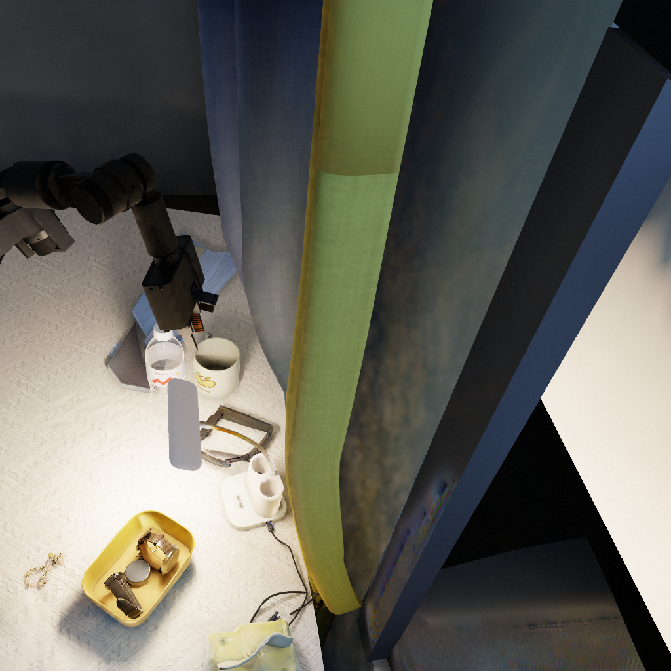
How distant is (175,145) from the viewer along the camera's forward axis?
2777mm

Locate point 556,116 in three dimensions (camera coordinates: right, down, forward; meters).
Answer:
(0.172, -0.170, 0.512)

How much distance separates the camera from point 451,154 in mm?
703

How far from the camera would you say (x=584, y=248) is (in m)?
0.46

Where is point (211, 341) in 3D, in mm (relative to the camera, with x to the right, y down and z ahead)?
(-240, 11, 1277)

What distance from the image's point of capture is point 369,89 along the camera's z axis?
397 millimetres

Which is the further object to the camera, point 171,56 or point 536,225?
point 171,56

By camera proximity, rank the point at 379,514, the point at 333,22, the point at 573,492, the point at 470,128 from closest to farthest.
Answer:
the point at 333,22, the point at 470,128, the point at 379,514, the point at 573,492

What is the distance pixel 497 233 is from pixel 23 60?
2.39 m

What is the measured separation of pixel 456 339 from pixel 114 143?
7.849ft

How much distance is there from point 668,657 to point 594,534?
375mm

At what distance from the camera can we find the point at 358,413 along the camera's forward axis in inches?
44.18

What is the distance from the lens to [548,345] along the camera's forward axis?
0.53 m

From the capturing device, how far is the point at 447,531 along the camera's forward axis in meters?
0.76

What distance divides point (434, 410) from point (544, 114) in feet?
1.23

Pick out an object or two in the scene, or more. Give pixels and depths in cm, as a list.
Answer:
- cream mug [212, 384]: 124.5 cm
- dark strap wristwatch [132, 605]: 94.7 cm
- white desk lamp [264, 499]: 108.0 cm
- dark notebook [125, 369]: 127.6 cm

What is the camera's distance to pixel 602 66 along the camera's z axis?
42.2cm

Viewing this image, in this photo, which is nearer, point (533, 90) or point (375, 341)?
point (533, 90)
